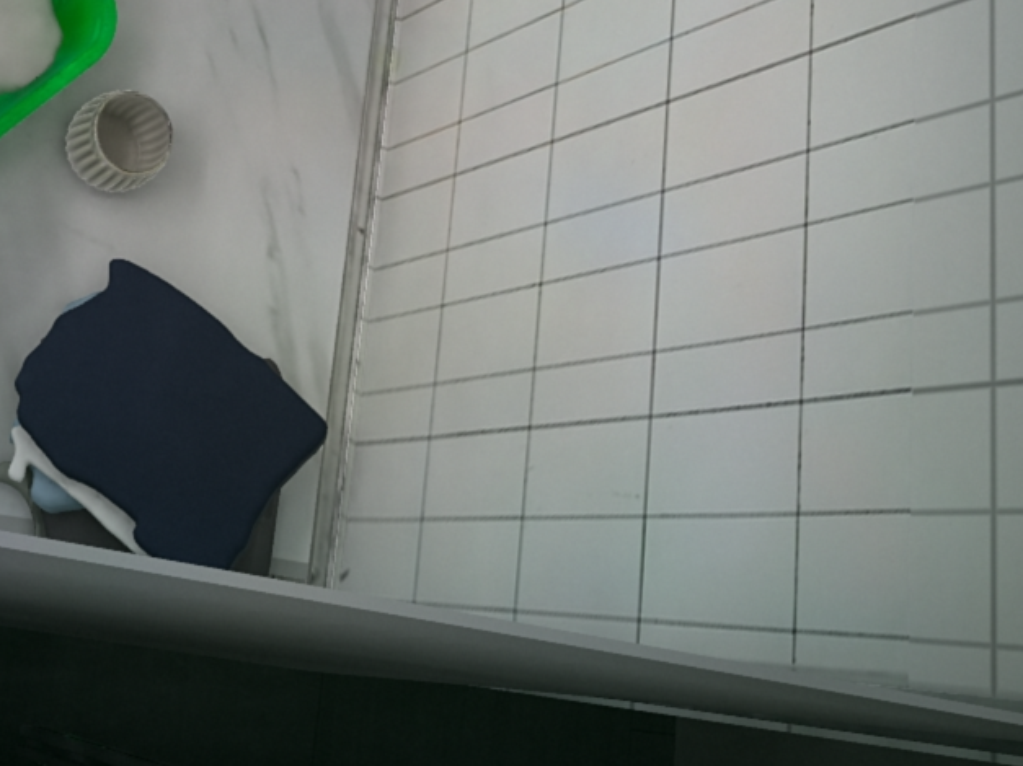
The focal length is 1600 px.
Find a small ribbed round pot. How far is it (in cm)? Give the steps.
Position in the image: (110, 124)
Endpoints: (81, 178), (157, 102)
Span in pixels = sqrt((157 - 81)^2 + (178 - 102)^2) = 107 px
Real span: about 10.2 cm
Depth = focal length * real span / span in pixels = 1600 * 10.2 / 107 = 152.5 cm
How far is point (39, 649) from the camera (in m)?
2.21
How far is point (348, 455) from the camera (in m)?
1.66
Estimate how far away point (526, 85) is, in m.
1.55
